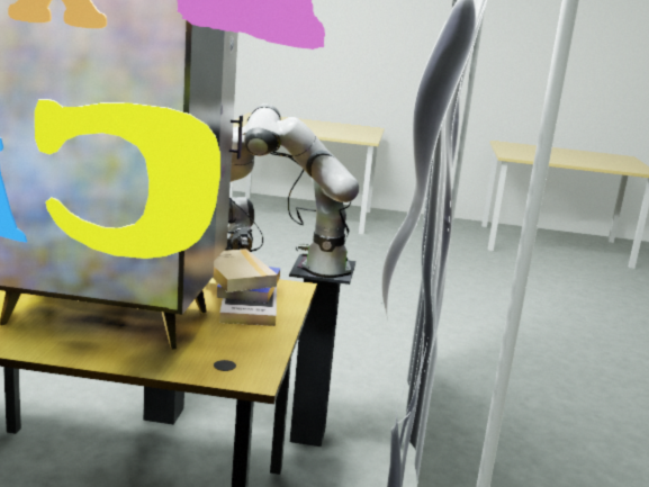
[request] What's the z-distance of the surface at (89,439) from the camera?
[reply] 2.92 m.
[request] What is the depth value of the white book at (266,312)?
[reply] 2.30 m.
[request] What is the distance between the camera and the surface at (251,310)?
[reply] 2.30 m.
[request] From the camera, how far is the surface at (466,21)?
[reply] 1.60 m.
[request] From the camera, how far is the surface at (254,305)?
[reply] 2.35 m.
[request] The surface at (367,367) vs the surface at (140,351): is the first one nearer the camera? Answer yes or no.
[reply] No.
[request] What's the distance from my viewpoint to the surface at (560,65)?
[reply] 1.20 m.
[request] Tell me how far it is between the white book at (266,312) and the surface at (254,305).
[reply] 0.06 m.
